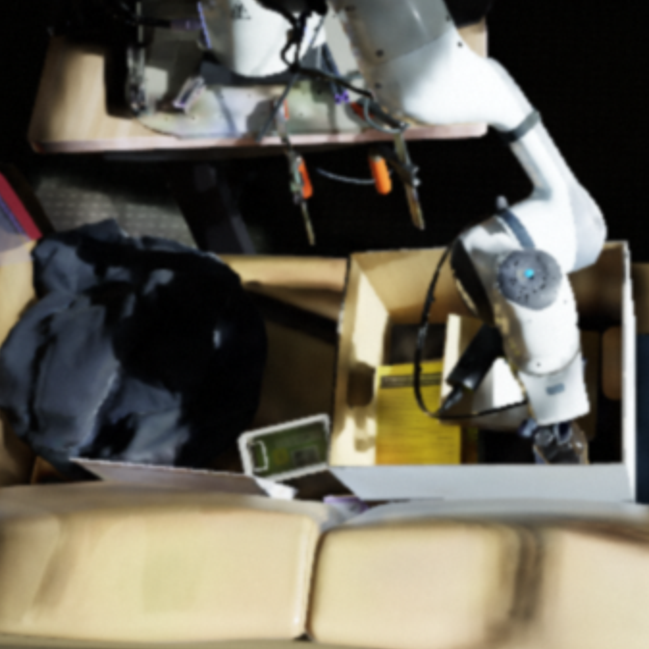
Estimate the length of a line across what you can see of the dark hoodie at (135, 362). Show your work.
Real span: about 39.1 cm
Opposite edges: (13, 323), (259, 402)
Apparent span = sqrt((259 - 13)^2 + (402 - 323)^2) = 258 px
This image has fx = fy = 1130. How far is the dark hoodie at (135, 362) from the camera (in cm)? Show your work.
Distance = focal length * real span / apparent span = 1130 * 39.1 / 258 = 171.3 cm
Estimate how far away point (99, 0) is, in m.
1.803
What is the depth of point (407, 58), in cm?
113.3
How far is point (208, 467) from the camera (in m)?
1.715
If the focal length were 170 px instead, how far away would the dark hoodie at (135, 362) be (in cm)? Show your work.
Distance = focal length * real span / apparent span = 170 * 39.1 / 258 = 25.8 cm
